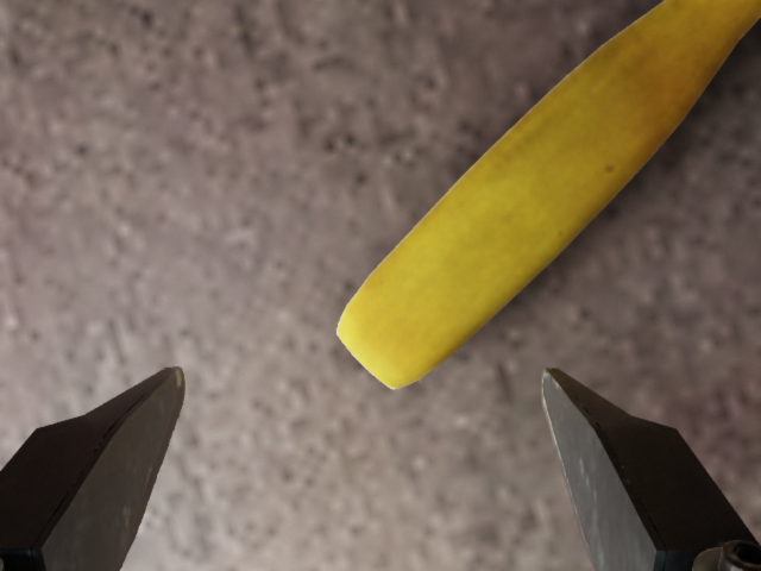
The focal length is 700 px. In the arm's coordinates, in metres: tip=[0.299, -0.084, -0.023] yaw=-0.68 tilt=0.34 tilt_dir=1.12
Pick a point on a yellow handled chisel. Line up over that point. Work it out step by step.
Yellow handled chisel: at (420, 322)
Spot straight below the gripper: (377, 349)
Offset right in the picture ≈ 0.011 m
Offset up in the picture ≈ 0.007 m
Picture right, in the arm's axes = (cos(yaw), sin(yaw)) = (cos(-0.68), sin(-0.68)) = (0.778, -0.629)
Picture up, in the arm's axes = (-sin(yaw), cos(yaw)) = (0.629, 0.778)
Move = offset right × picture right + offset up × picture up = 0.011 × (0.778, -0.629) + 0.007 × (0.629, 0.778) = (0.013, -0.001) m
Target = tip + move = (0.299, -0.084) + (0.013, -0.001) = (0.312, -0.085) m
Length of the move = √(0.013² + (-0.001)²) = 0.013 m
Lined up already (within 0.02 m)? 0.013 < 0.02, so yes
